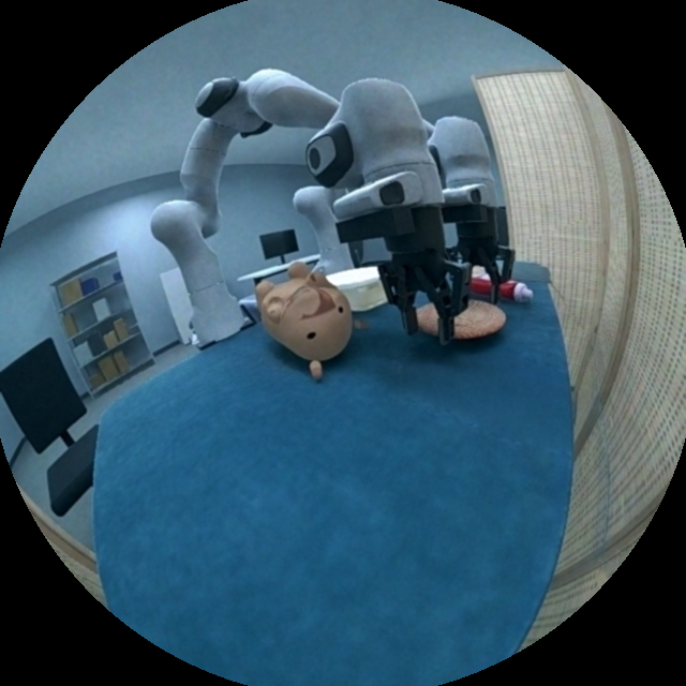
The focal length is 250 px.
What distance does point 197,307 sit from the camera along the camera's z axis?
55.6cm

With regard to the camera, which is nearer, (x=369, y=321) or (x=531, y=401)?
(x=531, y=401)

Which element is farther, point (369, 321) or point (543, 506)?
point (369, 321)

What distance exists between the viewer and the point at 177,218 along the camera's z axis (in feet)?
1.357

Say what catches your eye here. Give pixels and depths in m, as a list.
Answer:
- brown plush animal (301, 325): 0.315 m
- office chair (88, 453): 0.544 m

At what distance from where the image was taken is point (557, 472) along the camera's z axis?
0.120 m

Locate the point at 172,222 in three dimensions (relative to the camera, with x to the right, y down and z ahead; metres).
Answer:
(-0.382, -0.270, 0.408)

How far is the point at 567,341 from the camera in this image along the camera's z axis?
2.828 feet

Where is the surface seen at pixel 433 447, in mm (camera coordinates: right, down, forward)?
(78, 90, 188)

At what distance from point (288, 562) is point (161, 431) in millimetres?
274

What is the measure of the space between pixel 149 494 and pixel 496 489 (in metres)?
0.325

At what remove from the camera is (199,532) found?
135 mm

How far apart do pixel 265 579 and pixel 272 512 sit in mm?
58

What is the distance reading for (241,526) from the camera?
14.3cm

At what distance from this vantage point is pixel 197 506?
0.160 metres

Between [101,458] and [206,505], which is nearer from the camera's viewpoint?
[206,505]

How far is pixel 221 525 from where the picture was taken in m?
0.143

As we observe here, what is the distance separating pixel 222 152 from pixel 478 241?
61.6cm
